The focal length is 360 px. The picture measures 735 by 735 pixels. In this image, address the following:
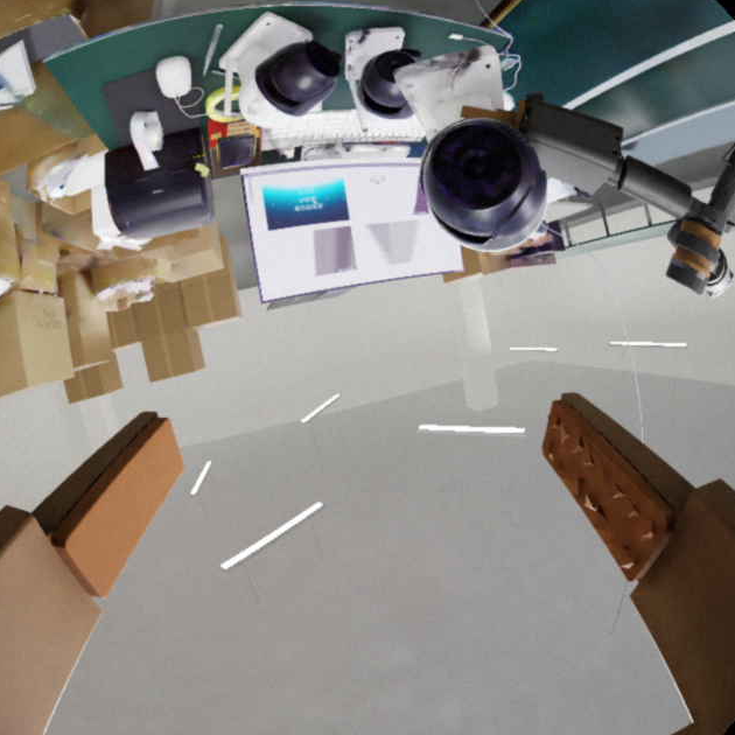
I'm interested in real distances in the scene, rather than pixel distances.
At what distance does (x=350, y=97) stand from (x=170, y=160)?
1.388ft

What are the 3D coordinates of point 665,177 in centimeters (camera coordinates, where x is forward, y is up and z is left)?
(24.0, 19.2, -30.6)

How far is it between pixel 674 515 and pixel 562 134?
1.103 ft

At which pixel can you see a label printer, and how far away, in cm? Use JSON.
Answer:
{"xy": [184, 170], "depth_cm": 61.2}

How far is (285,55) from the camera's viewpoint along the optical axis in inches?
13.62

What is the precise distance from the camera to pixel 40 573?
2.5 cm

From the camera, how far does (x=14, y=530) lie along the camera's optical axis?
0.024m

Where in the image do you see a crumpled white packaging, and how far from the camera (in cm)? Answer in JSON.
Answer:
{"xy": [56, 184], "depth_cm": 68.3}

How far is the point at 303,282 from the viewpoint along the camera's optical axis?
80.6 centimetres

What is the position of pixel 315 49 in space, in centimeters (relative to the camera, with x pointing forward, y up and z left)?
(35.4, 43.9, 6.5)

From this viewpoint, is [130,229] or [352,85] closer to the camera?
[352,85]

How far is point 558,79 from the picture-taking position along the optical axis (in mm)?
608

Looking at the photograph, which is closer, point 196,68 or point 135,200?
point 196,68

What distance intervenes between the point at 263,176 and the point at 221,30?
373mm

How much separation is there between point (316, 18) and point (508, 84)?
1.722ft

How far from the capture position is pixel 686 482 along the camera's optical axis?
34 mm

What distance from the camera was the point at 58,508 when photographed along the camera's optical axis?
0.033m

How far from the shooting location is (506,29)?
0.441 m
